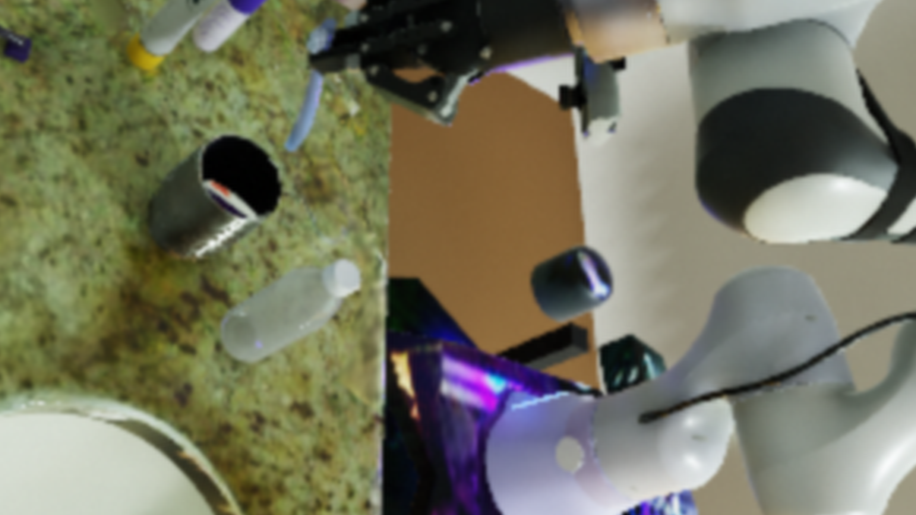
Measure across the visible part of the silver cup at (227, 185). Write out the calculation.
Physical span ≈ 12.1 cm
Opposite edges: (164, 249), (265, 148)
Span in pixels = √((265 − 164)² + (249 − 148)²) = 143 px
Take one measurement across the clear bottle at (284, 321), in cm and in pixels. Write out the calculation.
Physical span ≈ 5.1 cm
Opposite edges: (264, 287), (295, 340)
Span in pixels = √((295 − 264)² + (340 − 287)²) = 61 px
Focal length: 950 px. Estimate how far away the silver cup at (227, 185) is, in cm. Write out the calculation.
Depth = focal length × physical span / span in pixels = 950 × 12.1 / 143 = 80.4 cm
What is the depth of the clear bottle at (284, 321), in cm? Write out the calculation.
Depth = focal length × physical span / span in pixels = 950 × 5.1 / 61 = 79.4 cm
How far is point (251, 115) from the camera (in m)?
0.965
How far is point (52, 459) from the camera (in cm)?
79.2
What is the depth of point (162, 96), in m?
0.901
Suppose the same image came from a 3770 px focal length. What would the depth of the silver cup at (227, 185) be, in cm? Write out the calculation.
Depth = focal length × physical span / span in pixels = 3770 × 12.1 / 143 = 319.0 cm
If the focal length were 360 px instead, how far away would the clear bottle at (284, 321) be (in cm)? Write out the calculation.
Depth = focal length × physical span / span in pixels = 360 × 5.1 / 61 = 30.1 cm
